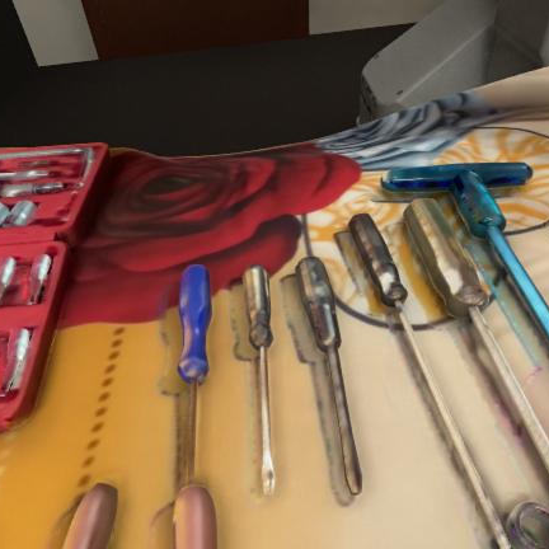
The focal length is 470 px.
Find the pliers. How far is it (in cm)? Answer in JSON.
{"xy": [187, 508], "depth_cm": 18.3}
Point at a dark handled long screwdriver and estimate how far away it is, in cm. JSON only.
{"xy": [364, 237], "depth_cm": 29.7}
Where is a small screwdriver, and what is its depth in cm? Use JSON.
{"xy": [254, 276], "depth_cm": 27.6}
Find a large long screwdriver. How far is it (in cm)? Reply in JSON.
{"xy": [437, 231], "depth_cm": 28.7}
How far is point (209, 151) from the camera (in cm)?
148.4
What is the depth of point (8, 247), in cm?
30.1
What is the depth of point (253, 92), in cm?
179.1
